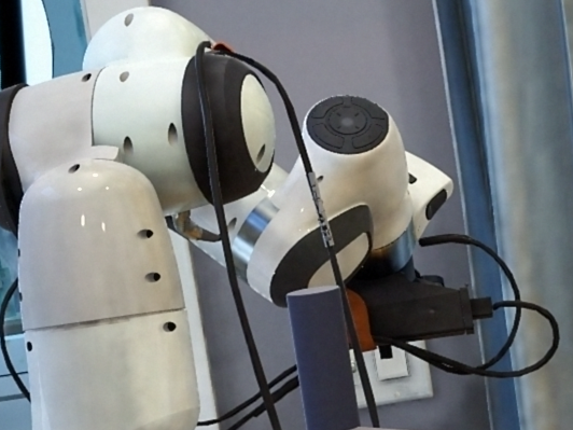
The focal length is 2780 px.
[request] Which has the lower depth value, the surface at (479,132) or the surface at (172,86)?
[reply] the surface at (172,86)
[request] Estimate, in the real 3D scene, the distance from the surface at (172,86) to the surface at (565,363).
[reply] 0.75 metres
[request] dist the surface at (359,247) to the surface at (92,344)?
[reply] 0.53 metres
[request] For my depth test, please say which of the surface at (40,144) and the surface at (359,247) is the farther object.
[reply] the surface at (359,247)
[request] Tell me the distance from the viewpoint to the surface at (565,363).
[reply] 2.54 metres
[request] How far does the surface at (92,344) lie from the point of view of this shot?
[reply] 1.83 metres
